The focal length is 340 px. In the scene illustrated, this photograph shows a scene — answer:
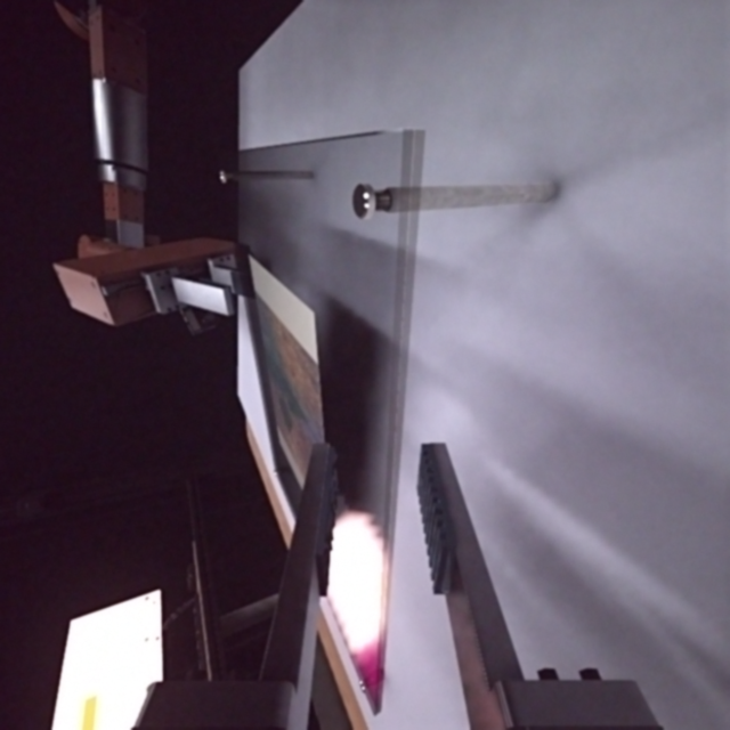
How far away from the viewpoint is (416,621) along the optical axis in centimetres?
20.1

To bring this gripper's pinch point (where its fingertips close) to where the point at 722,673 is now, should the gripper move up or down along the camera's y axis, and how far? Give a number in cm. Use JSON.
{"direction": "down", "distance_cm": 3.7}

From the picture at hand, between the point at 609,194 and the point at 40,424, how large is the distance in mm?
1639

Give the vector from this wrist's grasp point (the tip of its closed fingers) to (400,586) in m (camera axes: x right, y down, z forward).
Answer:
(0.017, 0.097, 0.079)

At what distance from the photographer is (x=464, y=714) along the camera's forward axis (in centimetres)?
17.1

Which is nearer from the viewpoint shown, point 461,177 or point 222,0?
point 461,177

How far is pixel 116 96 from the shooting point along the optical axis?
41.1cm

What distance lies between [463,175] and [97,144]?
1.642 feet

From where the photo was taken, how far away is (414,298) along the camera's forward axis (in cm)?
17.9

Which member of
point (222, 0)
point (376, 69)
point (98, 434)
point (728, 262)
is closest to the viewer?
point (728, 262)

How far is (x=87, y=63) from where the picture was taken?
88.5cm

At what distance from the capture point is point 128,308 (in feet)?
1.00

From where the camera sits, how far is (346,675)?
13.70 inches

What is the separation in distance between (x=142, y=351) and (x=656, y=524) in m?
1.46

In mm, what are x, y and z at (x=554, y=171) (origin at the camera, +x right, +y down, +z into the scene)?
(62, -63, 112)

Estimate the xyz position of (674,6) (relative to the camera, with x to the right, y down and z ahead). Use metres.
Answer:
(0.075, -0.087, 0.084)

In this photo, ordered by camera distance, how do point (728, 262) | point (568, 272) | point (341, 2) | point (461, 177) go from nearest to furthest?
point (728, 262)
point (568, 272)
point (461, 177)
point (341, 2)

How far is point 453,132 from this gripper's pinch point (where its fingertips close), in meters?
0.14

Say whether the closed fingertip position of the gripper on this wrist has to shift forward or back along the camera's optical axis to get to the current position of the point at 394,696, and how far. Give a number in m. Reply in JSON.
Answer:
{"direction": "forward", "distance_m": 0.098}

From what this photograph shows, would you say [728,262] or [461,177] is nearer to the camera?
[728,262]

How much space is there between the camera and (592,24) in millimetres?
99

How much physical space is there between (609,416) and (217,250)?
1.227ft

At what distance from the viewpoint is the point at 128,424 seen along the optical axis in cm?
133.7

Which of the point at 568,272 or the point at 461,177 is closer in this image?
the point at 568,272

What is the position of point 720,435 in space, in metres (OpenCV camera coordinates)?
(0.085, 0.017, 0.083)

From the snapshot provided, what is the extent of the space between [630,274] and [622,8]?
7.1cm

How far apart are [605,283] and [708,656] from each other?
101mm
